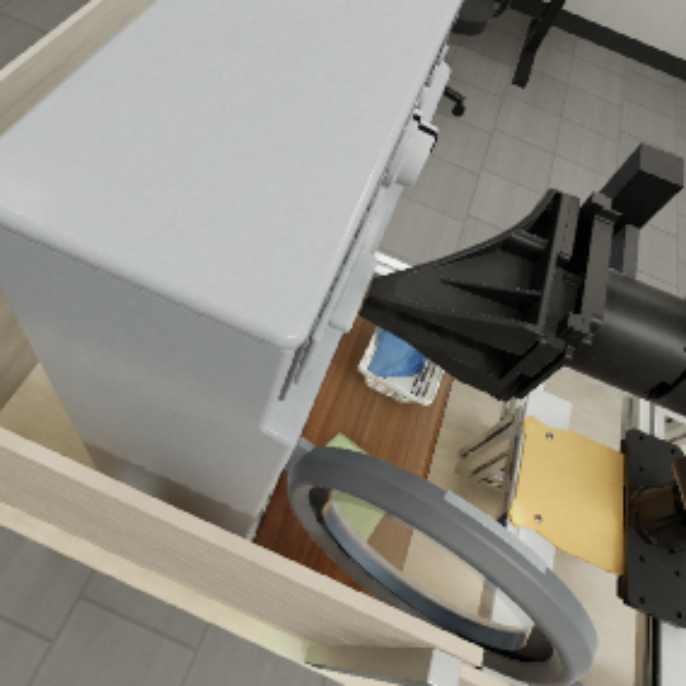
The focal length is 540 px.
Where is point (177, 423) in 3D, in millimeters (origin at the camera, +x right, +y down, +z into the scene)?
(-96, 45, 308)

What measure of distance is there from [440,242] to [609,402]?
121.2cm

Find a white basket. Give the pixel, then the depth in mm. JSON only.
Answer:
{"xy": [433, 382], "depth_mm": 697}

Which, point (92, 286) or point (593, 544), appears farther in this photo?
point (593, 544)

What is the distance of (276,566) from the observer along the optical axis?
0.339 m

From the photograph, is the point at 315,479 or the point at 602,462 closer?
the point at 315,479

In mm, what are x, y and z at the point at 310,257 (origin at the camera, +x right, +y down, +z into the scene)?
(-13, -34, 208)

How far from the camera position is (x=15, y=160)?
0.643 feet

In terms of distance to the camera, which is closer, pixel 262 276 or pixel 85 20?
pixel 262 276

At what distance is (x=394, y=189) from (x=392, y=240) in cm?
169.0

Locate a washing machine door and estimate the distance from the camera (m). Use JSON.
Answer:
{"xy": [479, 561], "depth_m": 0.321}

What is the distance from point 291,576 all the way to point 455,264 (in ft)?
0.696

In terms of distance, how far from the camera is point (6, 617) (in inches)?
48.01

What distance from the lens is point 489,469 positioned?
80.3cm

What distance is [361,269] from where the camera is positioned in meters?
0.276

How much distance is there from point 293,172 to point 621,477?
1.931 feet

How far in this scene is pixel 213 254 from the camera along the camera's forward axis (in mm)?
198

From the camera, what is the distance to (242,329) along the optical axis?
191 mm

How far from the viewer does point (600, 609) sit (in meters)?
0.811
